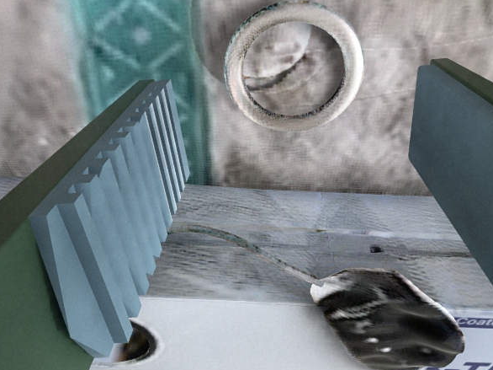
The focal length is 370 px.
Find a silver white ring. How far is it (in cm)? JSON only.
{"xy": [347, 90], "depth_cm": 10.4}
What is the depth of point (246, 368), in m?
0.117
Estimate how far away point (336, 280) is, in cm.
8.6
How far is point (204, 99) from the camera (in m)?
0.108
